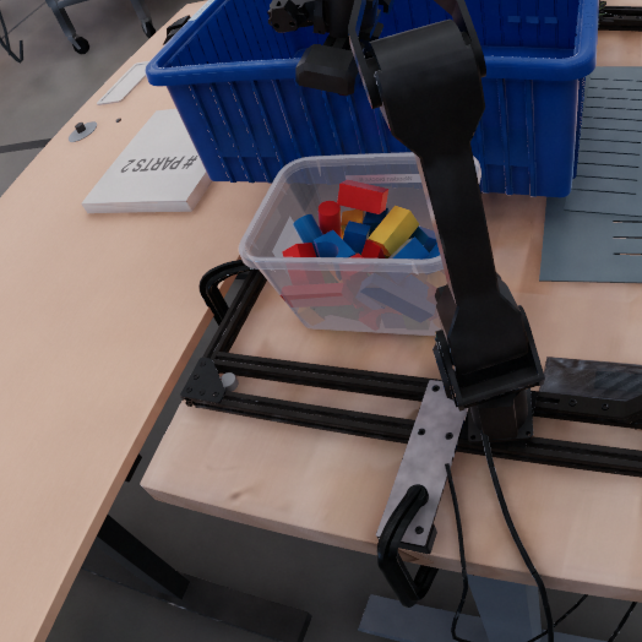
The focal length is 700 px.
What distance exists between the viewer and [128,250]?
1129mm

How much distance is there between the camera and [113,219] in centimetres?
121.0

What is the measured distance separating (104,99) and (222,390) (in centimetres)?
107.7

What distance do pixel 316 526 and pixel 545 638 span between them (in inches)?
31.11

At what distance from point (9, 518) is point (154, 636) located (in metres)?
0.837

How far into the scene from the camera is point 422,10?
108.4 cm

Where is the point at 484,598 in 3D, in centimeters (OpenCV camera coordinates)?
(23.8, 41.0, 95.4)

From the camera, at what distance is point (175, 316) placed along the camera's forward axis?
3.218 ft

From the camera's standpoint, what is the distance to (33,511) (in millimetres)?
823

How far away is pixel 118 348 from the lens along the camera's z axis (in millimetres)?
975

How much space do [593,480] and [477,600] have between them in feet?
1.433

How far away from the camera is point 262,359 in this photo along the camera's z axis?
0.840 m

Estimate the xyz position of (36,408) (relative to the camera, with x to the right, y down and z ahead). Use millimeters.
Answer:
(-413, 124, 947)

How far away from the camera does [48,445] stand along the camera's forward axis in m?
0.891

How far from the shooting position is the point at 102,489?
2.671 ft

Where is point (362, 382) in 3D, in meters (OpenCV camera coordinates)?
(0.046, 0.069, 0.772)

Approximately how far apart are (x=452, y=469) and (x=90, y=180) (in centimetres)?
98.8
